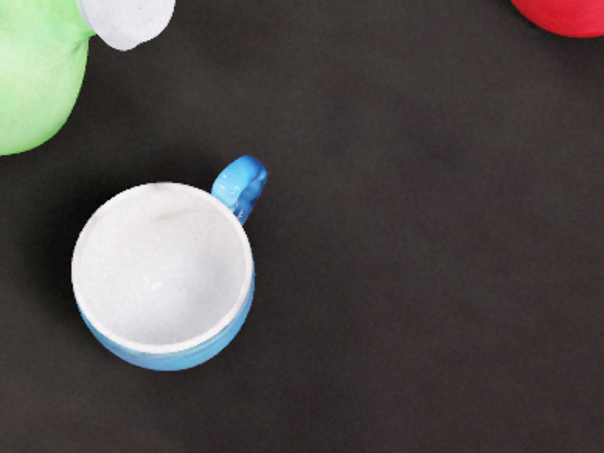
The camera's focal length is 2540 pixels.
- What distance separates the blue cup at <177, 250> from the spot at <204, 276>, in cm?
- 1.3 centimetres
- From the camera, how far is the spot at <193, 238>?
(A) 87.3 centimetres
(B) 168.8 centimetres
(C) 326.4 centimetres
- (A) 87.3 centimetres
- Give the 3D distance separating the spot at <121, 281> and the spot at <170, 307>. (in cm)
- 2.0 centimetres
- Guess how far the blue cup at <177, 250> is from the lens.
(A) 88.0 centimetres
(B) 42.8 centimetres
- (A) 88.0 centimetres
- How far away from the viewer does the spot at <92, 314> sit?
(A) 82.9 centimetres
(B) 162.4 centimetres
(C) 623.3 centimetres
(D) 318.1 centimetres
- (A) 82.9 centimetres
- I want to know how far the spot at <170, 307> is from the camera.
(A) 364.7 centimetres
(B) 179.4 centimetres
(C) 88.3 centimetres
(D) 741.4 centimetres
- (C) 88.3 centimetres
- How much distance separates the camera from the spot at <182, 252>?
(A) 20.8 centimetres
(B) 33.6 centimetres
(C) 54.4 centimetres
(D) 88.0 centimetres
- (D) 88.0 centimetres
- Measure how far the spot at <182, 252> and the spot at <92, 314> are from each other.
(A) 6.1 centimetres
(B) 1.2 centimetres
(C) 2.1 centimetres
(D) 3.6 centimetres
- (A) 6.1 centimetres
